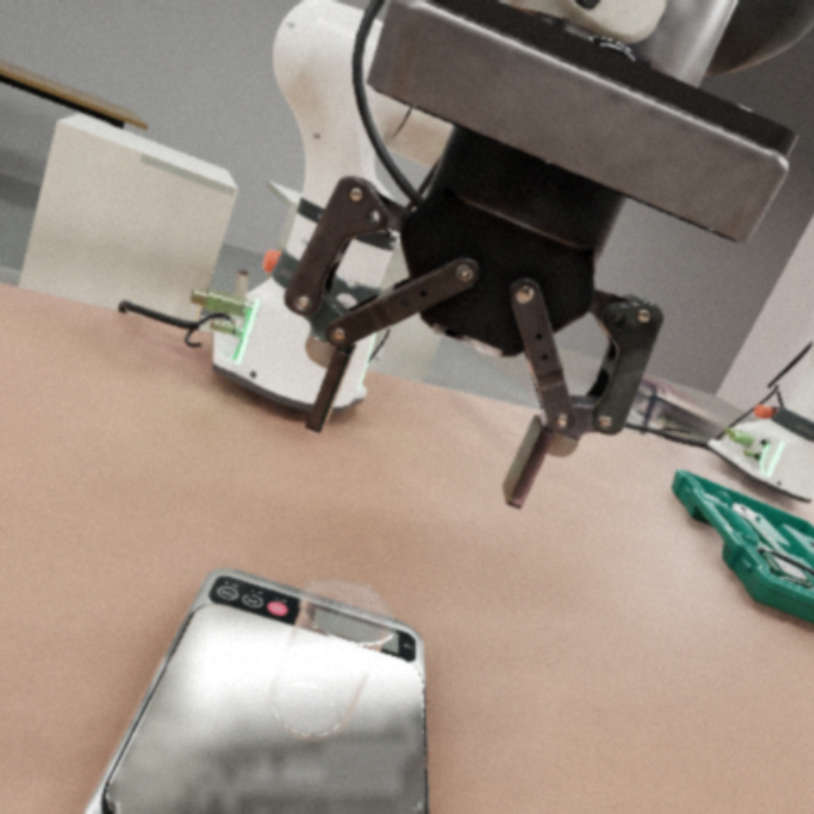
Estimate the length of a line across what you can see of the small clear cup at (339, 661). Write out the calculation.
Physical size ≈ 4.2 cm
Endpoints: (286, 645), (371, 672)
Size in the image = sqrt((371 - 286)^2 + (672 - 645)^2) = 89 px
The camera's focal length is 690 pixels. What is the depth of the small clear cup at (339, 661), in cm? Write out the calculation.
Depth = focal length * physical size / size in the image = 690 * 4.2 / 89 = 32.6 cm
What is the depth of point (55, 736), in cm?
31.3
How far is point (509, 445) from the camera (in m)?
1.006
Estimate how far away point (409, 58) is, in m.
0.185
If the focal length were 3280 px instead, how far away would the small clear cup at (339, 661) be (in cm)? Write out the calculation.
Depth = focal length * physical size / size in the image = 3280 * 4.2 / 89 = 154.8 cm
